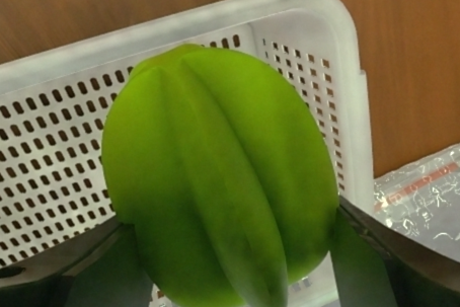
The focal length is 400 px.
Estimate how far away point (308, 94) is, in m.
0.290
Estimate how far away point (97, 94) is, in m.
0.307
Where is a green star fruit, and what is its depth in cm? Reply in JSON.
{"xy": [248, 179], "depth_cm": 10.3}
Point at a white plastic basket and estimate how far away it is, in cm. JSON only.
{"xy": [318, 15], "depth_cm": 22.6}
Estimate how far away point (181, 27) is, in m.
0.200
